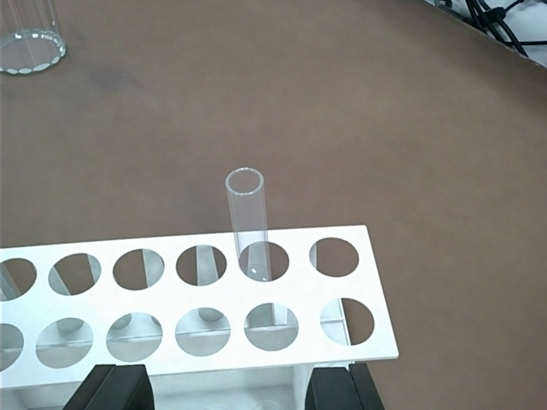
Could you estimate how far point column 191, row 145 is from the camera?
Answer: 47.0 cm
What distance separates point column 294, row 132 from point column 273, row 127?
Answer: 1.8 cm
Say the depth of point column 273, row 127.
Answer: 48.5 cm
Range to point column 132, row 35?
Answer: 57.3 cm
